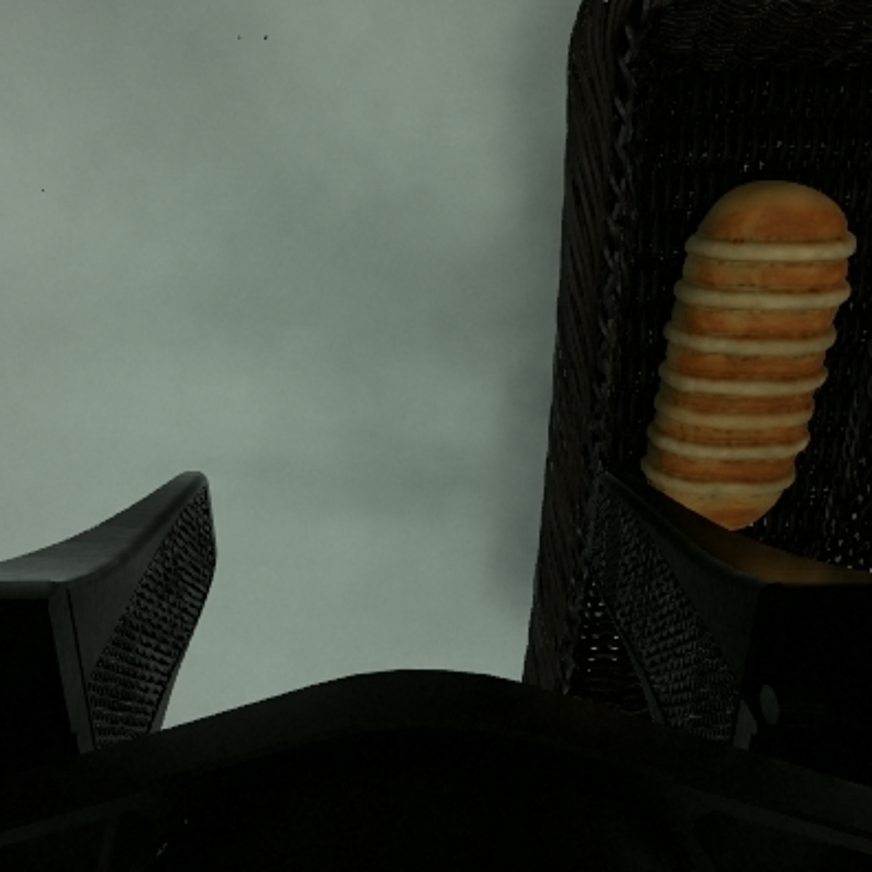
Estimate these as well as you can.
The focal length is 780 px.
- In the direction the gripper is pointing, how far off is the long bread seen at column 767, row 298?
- Approximately 14.0cm
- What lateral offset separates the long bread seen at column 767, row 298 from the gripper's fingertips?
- Right: 13.6cm
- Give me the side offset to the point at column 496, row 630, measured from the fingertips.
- Right: 5.2cm
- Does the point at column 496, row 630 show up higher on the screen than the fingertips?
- No
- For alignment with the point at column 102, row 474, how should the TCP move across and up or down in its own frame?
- Left: 14.3cm, then down: 8.5cm
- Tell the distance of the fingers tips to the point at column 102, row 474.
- Approximately 25.7cm
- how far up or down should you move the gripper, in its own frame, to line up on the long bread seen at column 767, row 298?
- Up: 1.4cm
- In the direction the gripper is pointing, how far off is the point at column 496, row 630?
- Approximately 20.0cm
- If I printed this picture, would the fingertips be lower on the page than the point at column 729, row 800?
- No
